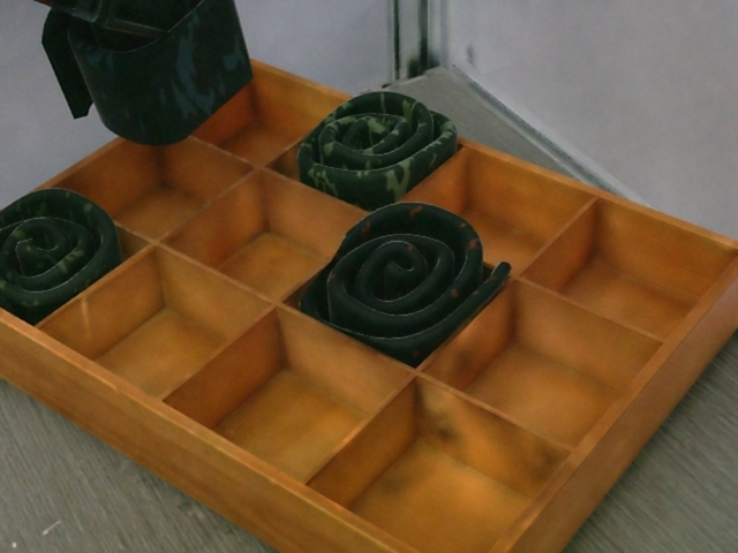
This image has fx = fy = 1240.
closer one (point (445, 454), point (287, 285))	point (445, 454)
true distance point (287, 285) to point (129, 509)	166 millimeters
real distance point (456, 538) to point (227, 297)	174 millimeters
